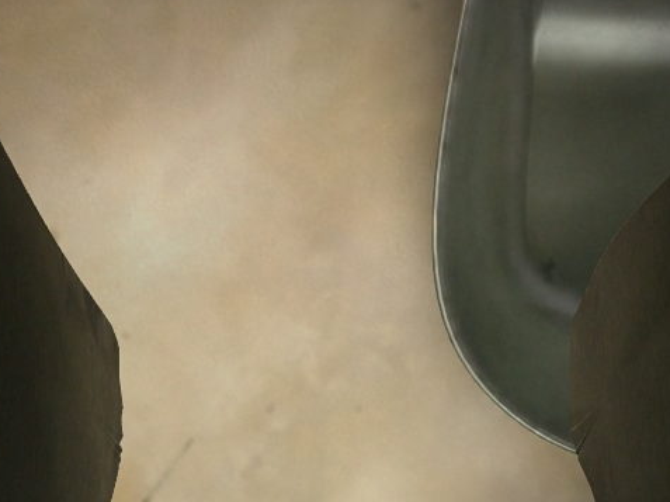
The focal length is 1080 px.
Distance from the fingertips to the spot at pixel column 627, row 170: 138 mm.
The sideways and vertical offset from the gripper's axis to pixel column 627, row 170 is 63 mm to the right and 30 mm down.
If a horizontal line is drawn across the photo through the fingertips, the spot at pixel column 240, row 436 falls below it.
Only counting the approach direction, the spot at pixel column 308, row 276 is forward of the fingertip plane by 121 mm.
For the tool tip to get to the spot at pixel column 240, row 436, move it 17 mm to the left, 91 mm down and 116 mm forward.
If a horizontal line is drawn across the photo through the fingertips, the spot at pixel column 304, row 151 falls above it.
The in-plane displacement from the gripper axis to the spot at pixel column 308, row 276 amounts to 2 mm to the left and 54 mm down.
